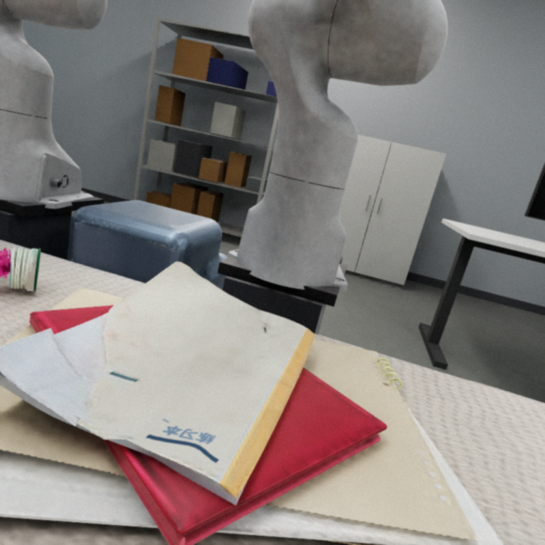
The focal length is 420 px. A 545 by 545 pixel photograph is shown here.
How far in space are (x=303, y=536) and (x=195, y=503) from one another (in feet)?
0.192

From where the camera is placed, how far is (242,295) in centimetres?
57.9

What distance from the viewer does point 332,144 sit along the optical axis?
0.527m

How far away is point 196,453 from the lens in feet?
0.636

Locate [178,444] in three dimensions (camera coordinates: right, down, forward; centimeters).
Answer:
(-4.5, 8.2, 19.7)

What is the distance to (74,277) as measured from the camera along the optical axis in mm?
457

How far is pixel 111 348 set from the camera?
0.855 feet

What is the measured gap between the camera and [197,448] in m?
0.197

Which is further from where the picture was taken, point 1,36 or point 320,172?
point 1,36

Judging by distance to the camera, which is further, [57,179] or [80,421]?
[57,179]

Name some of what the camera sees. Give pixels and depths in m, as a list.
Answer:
- feathered shuttlecock (15, 279): 0.378 m
- white notebook (208, 391): 0.246 m

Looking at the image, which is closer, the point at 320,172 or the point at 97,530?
the point at 97,530

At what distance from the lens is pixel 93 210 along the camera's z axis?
66.7 centimetres

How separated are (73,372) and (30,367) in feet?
0.069

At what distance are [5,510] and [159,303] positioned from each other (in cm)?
17.3

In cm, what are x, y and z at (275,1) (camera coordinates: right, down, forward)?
(0.4, -33.3, 51.1)

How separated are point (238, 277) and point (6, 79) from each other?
45.8 centimetres

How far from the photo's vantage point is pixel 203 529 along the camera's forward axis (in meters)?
0.177
